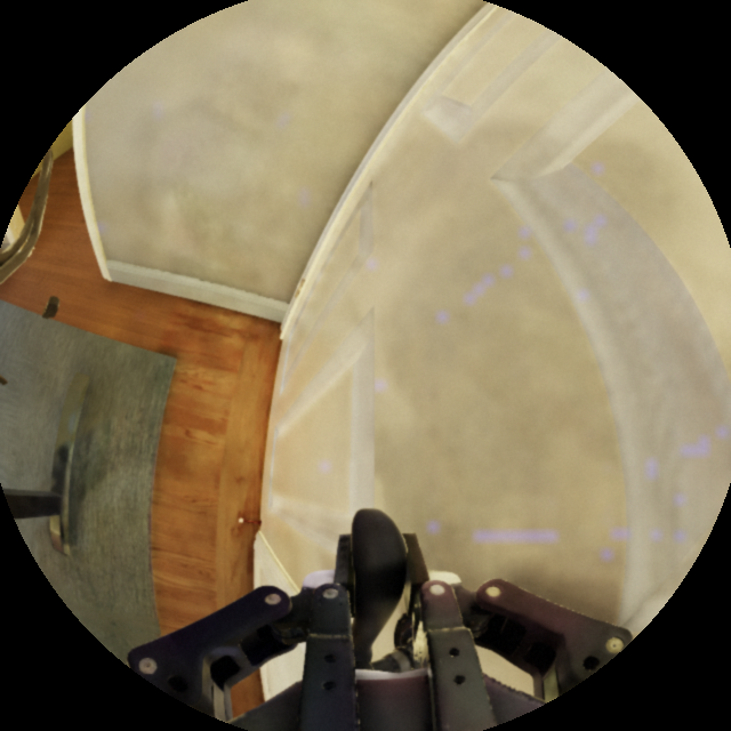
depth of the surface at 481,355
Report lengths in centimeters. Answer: About 13.1 cm from the camera.
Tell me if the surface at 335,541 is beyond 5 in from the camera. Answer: Yes
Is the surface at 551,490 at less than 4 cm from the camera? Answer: No
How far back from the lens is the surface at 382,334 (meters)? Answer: Depth: 0.245 m.
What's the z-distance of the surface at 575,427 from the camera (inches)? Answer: 3.0 in, roughly.
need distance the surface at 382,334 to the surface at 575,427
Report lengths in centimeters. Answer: Close to 18.8 cm.
